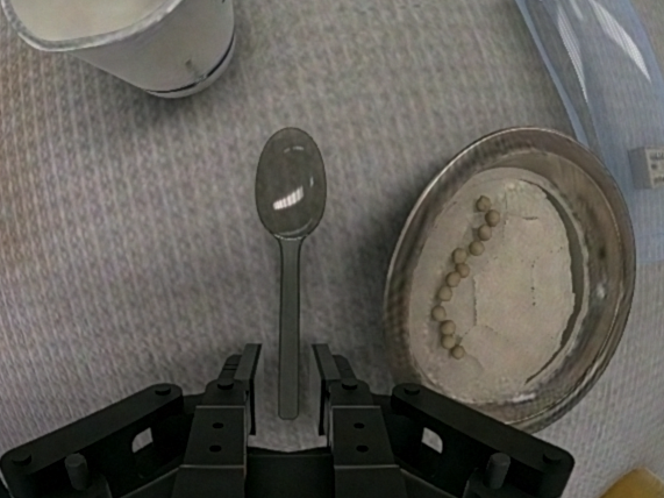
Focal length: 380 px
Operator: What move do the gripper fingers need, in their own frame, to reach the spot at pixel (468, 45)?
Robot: right 4 in, up 6 in, forward 1 in
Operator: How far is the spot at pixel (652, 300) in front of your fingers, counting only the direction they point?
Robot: 1 in
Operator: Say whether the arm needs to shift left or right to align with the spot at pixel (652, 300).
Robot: right
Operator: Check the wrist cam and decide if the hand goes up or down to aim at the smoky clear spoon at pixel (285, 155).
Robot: up
